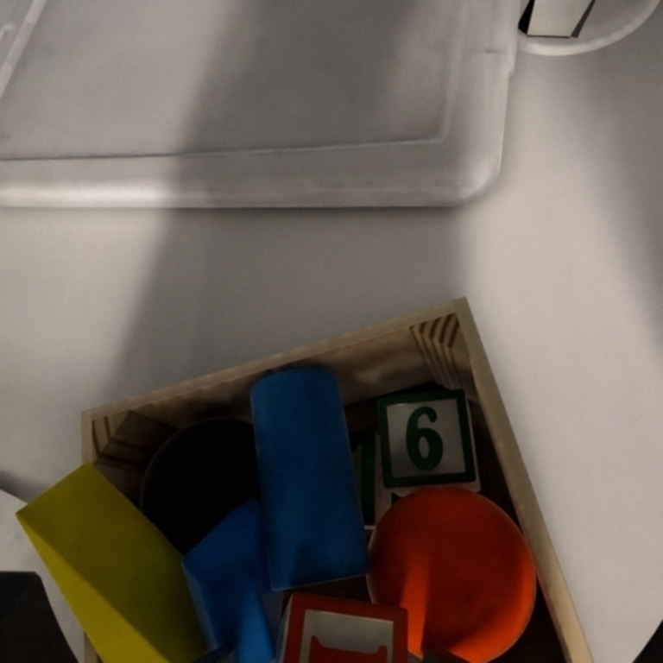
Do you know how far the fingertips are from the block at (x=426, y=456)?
About 64mm.
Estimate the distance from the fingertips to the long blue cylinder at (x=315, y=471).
About 47mm.
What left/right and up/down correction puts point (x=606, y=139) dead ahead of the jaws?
Right: 119mm, up: 123mm.
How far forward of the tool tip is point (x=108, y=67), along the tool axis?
About 267mm.
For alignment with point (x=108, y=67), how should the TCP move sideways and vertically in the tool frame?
Left: 132mm, up: 160mm.
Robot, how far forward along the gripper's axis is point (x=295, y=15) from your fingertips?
About 242mm.
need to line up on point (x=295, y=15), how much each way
Left: 17mm, up: 184mm.
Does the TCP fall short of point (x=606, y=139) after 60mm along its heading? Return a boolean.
True
